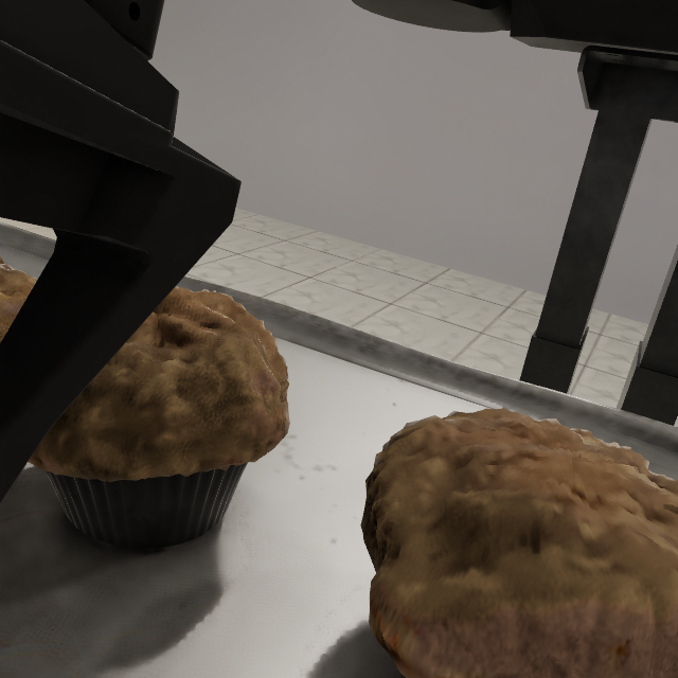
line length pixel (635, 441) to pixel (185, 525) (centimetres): 18.2
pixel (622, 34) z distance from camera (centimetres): 38.9
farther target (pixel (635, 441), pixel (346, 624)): pixel (635, 441)
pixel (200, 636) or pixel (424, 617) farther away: pixel (200, 636)
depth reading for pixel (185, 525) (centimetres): 17.0
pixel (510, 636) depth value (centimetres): 10.6
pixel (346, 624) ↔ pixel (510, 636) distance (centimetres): 6.1
